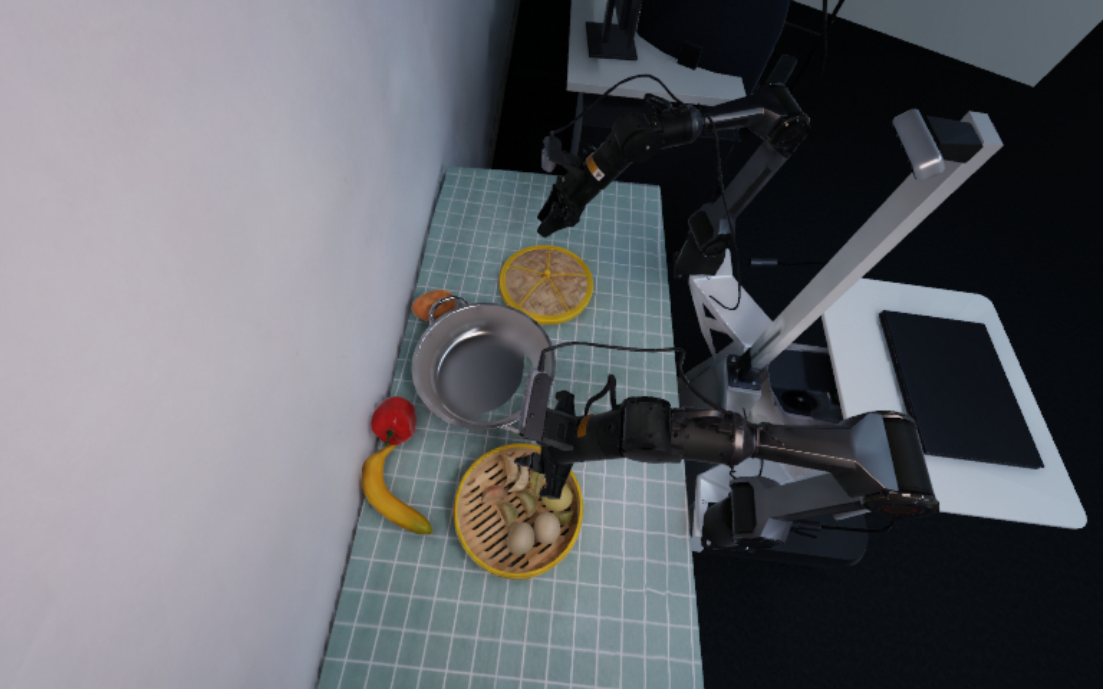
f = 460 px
Prompt: how wide the red bell pepper located at (399, 425) is?
Response: 8.4 centimeters

Prompt: Tell me the distance from the camera to the bamboo steamer lid located at (546, 280).
Response: 104.9 centimeters

